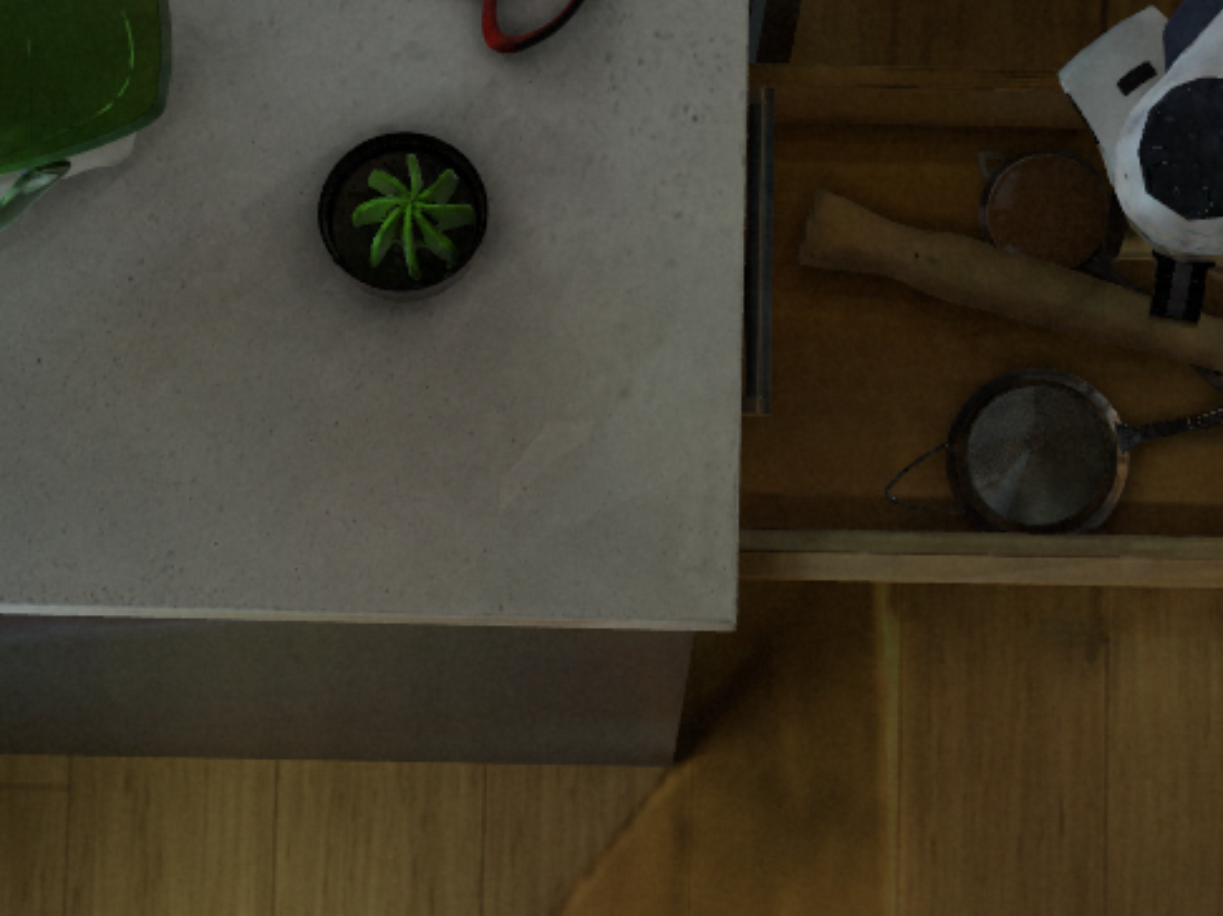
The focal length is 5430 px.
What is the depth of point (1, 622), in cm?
287.6
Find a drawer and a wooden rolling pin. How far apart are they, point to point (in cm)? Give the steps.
Drawer: at (760, 142), depth ≈ 277.9 cm
Wooden rolling pin: at (967, 263), depth ≈ 296.9 cm
Gap across the image ≈ 13.3 cm
Depth gap = 296.9 - 277.9 = 19.0 cm
Straight-line distance = sqrt(gap across the image^2 + depth gap^2) = sqrt(13.3^2 + 19.0^2) = 23.2 cm
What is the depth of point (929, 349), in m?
3.00
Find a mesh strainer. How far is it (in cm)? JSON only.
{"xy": [1070, 432], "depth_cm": 294.3}
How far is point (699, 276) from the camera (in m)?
2.69
